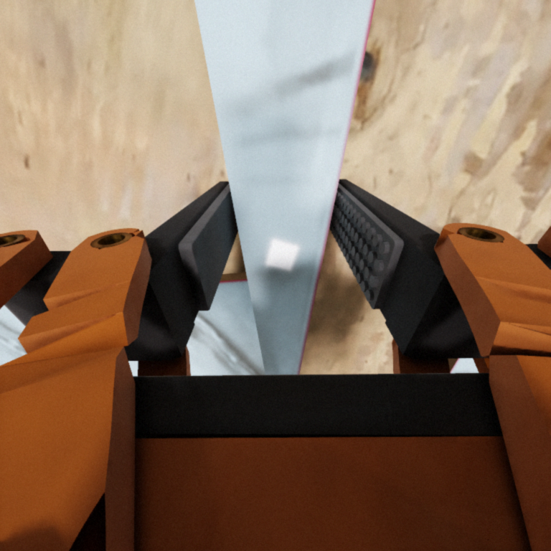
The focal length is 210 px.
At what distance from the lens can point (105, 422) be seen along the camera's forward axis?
1.4 centimetres

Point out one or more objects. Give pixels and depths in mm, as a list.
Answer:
- tapered tile offcut [253,56]: 74 mm

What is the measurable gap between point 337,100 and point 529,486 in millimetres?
100

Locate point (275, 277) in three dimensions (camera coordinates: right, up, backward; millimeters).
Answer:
(0, -1, -95)

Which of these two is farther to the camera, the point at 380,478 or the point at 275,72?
the point at 275,72

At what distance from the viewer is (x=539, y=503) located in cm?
1.2

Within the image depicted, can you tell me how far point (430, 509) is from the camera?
0.013 metres

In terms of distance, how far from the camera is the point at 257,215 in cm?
8.8

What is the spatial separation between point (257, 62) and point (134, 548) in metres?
0.109

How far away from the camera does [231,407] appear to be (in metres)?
0.019

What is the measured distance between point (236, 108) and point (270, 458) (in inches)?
3.85

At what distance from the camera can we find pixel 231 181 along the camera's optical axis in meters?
0.084

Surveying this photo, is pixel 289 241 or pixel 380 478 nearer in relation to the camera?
pixel 380 478

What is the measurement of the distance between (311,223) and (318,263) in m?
0.017

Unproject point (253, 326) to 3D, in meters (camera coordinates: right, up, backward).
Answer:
(-0.015, -0.035, -0.147)

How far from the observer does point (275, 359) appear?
0.106m

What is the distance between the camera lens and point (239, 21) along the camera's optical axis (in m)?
0.072

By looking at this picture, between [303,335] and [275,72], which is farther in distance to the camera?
[303,335]
